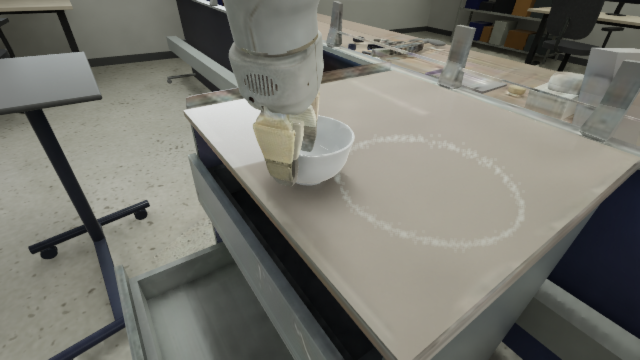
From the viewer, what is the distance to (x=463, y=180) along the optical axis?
48.2cm

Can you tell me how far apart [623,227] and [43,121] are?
5.519 ft

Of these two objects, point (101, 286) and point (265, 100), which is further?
point (101, 286)

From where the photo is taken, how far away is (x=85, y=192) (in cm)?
175.7

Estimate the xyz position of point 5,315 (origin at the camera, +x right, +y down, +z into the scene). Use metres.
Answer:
(-1.161, 0.500, 1.154)

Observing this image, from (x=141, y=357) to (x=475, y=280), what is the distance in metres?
0.595

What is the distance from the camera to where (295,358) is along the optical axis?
18.94 inches

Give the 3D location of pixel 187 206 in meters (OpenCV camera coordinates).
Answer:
(-0.718, 0.144, 1.694)

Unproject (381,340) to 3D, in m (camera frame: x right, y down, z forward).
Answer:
(0.053, 0.140, 0.272)

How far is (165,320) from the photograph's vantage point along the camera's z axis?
0.745 m

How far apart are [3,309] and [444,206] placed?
1.612 m

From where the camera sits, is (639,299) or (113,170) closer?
(639,299)

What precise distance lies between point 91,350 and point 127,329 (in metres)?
0.662

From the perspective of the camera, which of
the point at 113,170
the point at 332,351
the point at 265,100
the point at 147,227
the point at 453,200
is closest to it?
the point at 265,100

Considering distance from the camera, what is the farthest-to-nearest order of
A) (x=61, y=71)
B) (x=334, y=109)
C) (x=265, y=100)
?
(x=61, y=71) → (x=334, y=109) → (x=265, y=100)

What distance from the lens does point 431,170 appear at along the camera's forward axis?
0.502 meters

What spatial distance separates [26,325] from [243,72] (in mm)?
1441

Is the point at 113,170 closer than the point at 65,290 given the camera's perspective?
No

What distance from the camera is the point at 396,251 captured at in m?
0.357

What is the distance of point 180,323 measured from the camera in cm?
74.1

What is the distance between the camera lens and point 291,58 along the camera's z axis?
270mm

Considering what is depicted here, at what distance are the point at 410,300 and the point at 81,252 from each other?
1.615 metres

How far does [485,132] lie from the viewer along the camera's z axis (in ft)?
2.054
